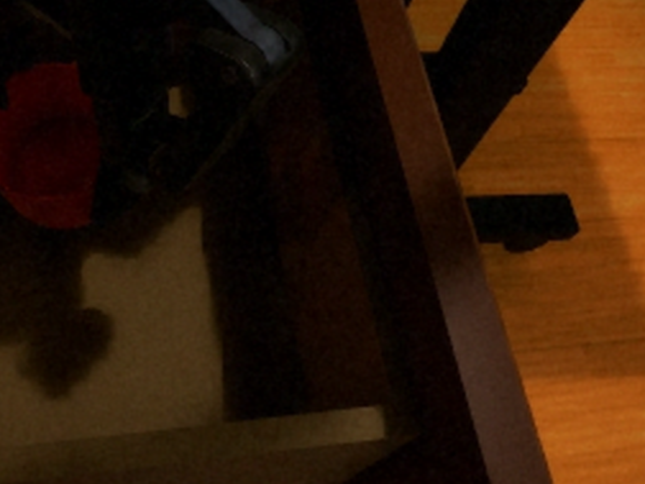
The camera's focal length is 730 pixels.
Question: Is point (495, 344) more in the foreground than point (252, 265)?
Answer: Yes.

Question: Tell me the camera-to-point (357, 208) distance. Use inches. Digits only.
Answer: 10.2

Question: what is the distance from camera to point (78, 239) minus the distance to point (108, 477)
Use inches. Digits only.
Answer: 4.7

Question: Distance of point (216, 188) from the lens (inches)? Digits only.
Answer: 13.9

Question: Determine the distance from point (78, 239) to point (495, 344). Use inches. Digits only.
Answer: 7.8

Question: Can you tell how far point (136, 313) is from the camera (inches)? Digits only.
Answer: 12.3

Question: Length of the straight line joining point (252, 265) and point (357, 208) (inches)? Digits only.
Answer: 3.7

